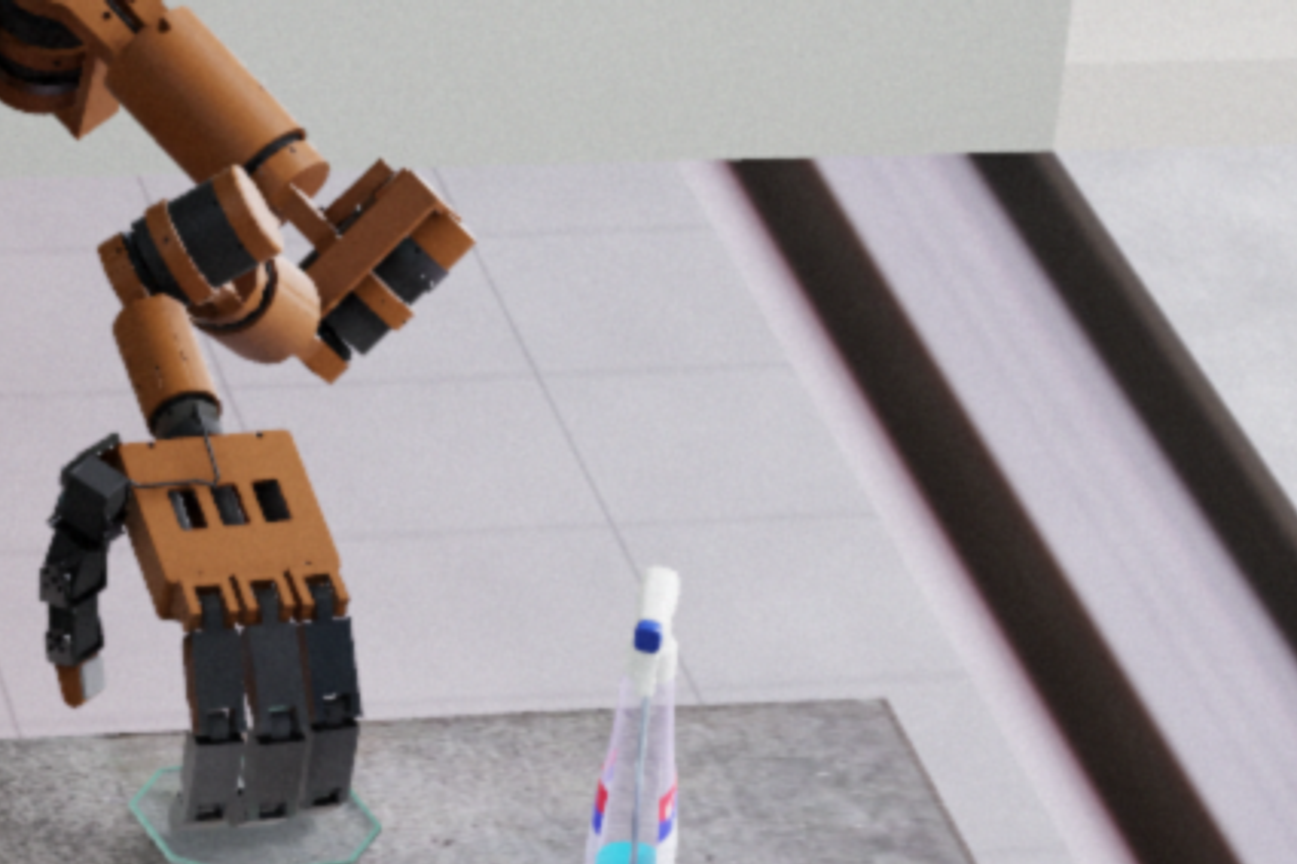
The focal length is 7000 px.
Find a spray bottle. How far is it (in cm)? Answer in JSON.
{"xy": [627, 786], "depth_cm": 429.7}
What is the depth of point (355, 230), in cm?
480.9
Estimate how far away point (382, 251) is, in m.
4.801
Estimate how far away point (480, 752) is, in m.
4.571
